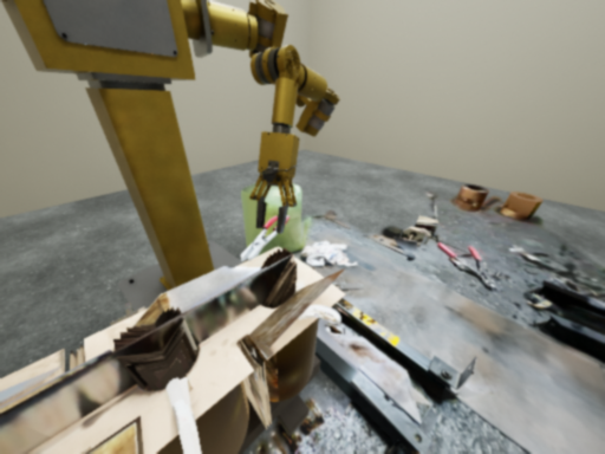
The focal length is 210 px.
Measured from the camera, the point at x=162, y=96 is 58.2 cm away.
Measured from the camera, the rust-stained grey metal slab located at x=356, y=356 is 63.9 cm away.
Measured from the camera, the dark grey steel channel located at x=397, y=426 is 50.7 cm away.
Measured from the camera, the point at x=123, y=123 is 54.0 cm away.
